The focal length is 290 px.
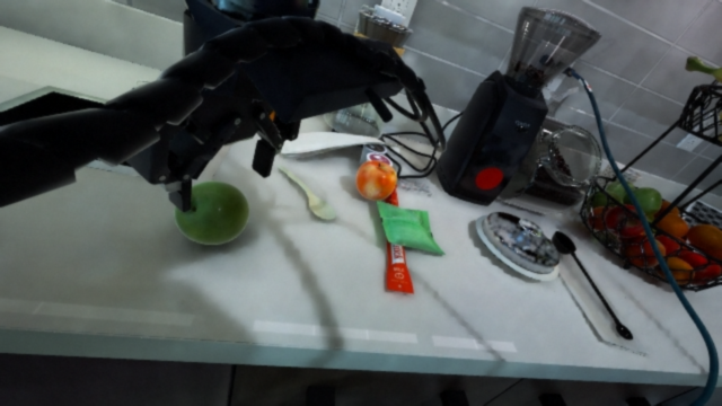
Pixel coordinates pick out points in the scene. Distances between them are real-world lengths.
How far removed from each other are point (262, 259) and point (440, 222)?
1.028 ft

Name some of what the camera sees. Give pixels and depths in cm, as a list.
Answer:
- folded white paper (305,148): 52.7 cm
- green snack packet (403,230): 42.4 cm
- silver lid (537,249): 46.9 cm
- green apple (213,213): 28.4 cm
- black coffee grinder (495,128): 51.4 cm
- blue power cable (714,377): 40.9 cm

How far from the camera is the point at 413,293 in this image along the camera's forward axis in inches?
13.90

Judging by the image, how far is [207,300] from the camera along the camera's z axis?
0.896 feet

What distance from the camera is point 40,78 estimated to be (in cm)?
47.0

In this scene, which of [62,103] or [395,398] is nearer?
[395,398]

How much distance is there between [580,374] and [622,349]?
0.088m

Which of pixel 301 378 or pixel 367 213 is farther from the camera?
pixel 367 213

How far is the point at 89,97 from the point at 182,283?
0.414 m

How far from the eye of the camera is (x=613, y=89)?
0.778 m

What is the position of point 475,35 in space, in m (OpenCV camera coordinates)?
(0.264, -0.386, 0.666)

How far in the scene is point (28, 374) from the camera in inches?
10.81

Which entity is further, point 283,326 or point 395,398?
point 395,398

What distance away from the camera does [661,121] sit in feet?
2.792

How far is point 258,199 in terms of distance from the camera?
0.408m

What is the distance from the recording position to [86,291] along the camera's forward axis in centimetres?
24.7

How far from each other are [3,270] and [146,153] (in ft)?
0.613

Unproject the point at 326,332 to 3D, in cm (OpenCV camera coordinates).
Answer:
(-3.4, 12.8, 28.6)
